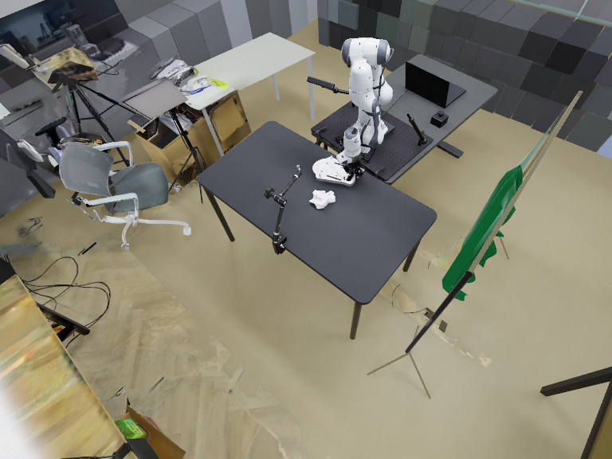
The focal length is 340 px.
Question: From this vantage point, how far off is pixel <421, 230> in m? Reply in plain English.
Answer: In this image, the depth of pixel <421, 230> is roughly 1.81 m.

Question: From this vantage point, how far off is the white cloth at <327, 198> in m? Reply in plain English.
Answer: In this image, the depth of the white cloth at <327, 198> is roughly 1.91 m.

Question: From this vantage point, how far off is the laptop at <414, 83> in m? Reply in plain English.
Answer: In this image, the depth of the laptop at <414, 83> is roughly 2.36 m.

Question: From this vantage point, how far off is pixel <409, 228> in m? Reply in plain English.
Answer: In this image, the depth of pixel <409, 228> is roughly 1.83 m.

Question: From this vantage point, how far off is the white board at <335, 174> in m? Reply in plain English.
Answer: In this image, the depth of the white board at <335, 174> is roughly 2.03 m.

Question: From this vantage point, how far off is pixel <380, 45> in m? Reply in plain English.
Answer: In this image, the depth of pixel <380, 45> is roughly 1.50 m.

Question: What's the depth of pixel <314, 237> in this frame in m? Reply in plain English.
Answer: Along the camera's viewing axis, pixel <314, 237> is 1.84 m out.

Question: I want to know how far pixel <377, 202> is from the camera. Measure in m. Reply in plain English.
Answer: The camera sees pixel <377, 202> at a depth of 1.93 m.

